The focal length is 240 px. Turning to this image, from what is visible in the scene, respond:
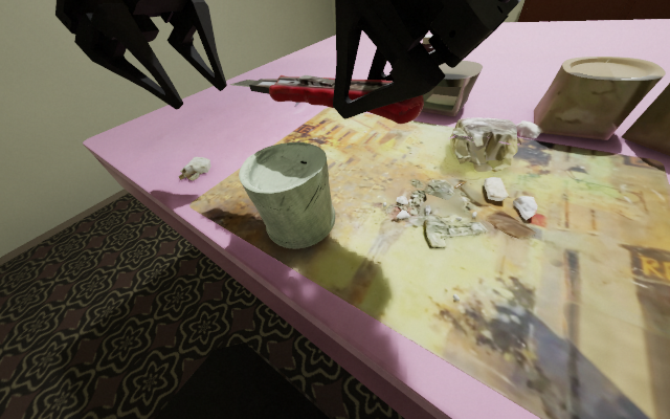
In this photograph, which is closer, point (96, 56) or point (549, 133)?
point (96, 56)

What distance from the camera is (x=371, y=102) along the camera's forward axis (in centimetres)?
15.2

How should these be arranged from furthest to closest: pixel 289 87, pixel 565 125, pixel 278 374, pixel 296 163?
pixel 278 374 > pixel 565 125 > pixel 296 163 > pixel 289 87

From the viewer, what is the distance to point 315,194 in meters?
0.208

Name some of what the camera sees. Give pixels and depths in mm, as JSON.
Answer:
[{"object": "olive-tan tapered block", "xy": [577, 93], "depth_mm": 296}, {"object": "small white chunk", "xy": [526, 207], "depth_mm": 241}, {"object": "red utility knife", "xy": [310, 88], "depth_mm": 198}, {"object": "pale green cylindrical container", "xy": [269, 182], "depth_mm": 213}, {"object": "pale angular chunk", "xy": [202, 166], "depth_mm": 365}]

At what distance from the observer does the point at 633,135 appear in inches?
11.90

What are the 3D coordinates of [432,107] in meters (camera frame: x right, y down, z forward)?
(0.176, -0.184, 0.423)

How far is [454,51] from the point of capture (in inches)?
3.84

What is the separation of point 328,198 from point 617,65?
422 mm

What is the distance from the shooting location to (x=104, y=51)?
0.211 m

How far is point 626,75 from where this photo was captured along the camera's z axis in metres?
0.284

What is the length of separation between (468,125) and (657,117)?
0.217m

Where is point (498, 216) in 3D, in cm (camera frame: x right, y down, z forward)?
(17.1, 0.7, 24.6)

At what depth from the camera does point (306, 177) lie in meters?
0.209

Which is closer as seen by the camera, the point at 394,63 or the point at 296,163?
the point at 394,63

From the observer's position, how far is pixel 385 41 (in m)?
0.112

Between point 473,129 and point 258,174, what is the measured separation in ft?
0.863

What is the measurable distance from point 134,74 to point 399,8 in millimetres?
250
